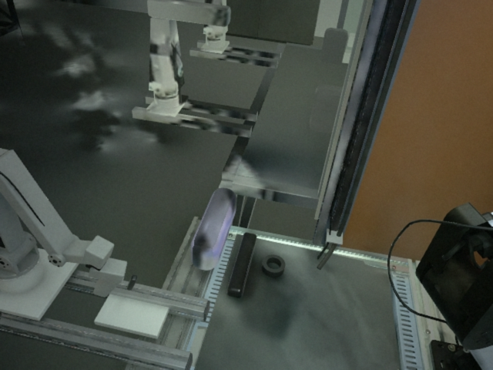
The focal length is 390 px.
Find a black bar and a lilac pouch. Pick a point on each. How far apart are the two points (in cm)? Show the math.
Black bar: at (237, 284), depth ≈ 78.3 cm
Lilac pouch: at (216, 220), depth ≈ 83.4 cm
Offset in the image plane ≈ 13.3 cm
Depth offset = 83.4 − 78.3 = 5.1 cm
Distance = √(offset in the image plane² + depth offset²) = √(13.3² + 5.1²) = 14.2 cm
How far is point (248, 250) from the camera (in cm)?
85.6
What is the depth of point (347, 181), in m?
0.804
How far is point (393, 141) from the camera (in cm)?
74.4
